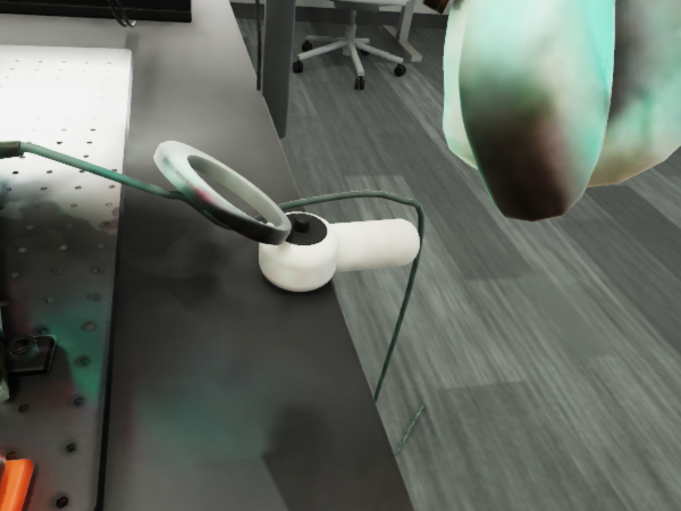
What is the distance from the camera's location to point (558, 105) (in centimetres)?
10.0

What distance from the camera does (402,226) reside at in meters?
0.350

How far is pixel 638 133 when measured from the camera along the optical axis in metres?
0.119

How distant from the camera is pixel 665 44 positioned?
110 mm

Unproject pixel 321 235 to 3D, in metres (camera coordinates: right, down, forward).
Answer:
(-0.013, -0.013, 0.319)

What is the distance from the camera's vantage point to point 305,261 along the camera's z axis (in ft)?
1.009

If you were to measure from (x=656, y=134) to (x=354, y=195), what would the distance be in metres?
0.294

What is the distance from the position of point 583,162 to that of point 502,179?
0.017 metres

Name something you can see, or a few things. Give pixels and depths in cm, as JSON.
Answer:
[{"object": "controller", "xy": [296, 241], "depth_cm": 31.0}]

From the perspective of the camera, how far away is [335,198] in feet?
1.320

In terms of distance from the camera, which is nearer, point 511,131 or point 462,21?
point 511,131

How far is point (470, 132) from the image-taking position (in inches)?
4.55

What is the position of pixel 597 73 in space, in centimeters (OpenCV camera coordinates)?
(5.2, -3.7, 10.3)

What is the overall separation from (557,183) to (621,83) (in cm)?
2.8

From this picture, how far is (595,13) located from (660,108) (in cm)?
3.0

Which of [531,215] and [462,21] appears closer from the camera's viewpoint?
[531,215]

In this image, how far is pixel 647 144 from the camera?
12.3 cm

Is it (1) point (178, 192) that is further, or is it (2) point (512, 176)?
(1) point (178, 192)
